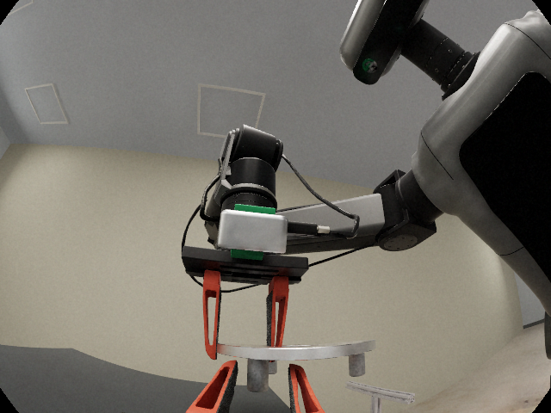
What's the range from the camera to the silver carrier plate at pixel (256, 354)?
1. 256 millimetres
2. 120 millimetres
2. 120 millimetres

What's the range from the camera to the spot at pixel (312, 21)?
1. 714 millimetres
2. 1280 millimetres
2. 1280 millimetres

What's the range from the camera to the spot at pixel (512, 142)?
1. 279 millimetres
2. 585 millimetres
3. 133 millimetres
3. 133 millimetres

What's the range from the camera to the spot at pixel (274, 354)?
1. 117 millimetres
2. 74 millimetres
3. 292 millimetres
4. 185 millimetres
1. 117 millimetres

